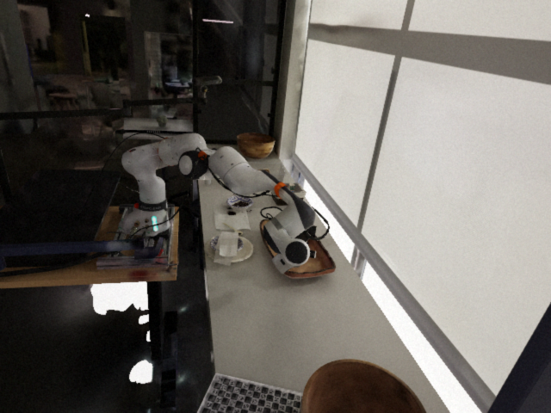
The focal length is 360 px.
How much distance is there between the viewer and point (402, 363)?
3.803ft

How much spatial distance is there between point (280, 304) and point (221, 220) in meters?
0.671

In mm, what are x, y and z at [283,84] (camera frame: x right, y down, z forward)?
(62, -929, 2728)

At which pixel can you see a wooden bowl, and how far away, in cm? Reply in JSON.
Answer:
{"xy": [247, 144], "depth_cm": 267.2}

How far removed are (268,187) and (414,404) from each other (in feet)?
2.422

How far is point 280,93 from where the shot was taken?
283.0 cm

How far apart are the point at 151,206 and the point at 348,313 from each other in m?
0.928

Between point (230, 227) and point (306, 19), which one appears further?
point (306, 19)

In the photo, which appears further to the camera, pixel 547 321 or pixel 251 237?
pixel 251 237

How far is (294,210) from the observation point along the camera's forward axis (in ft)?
3.725

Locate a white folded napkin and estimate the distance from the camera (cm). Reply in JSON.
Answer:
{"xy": [226, 241], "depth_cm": 162.8}

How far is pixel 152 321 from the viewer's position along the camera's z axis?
1852mm

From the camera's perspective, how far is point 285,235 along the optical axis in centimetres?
111.2

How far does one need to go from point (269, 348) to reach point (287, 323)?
5.19 inches

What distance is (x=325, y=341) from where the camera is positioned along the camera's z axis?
3.978 ft

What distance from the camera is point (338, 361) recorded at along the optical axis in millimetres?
959

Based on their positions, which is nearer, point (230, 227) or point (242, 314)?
point (242, 314)

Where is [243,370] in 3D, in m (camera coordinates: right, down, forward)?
(-0.098, 0.495, 1.080)

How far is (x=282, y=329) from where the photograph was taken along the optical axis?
124.0cm
